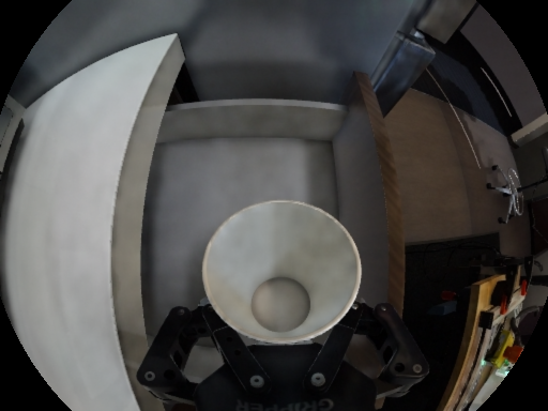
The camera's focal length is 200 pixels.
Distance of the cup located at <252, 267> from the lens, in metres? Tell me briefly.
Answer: About 0.167 m from the camera.
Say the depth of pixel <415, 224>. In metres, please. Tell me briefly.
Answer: That's 0.996 m.
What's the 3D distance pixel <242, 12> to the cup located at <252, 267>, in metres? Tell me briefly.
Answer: Around 0.248 m, point to point.
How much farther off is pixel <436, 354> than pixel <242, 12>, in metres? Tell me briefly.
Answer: Estimated 0.669 m.
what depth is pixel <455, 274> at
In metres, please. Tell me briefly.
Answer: I'd say 0.928 m.
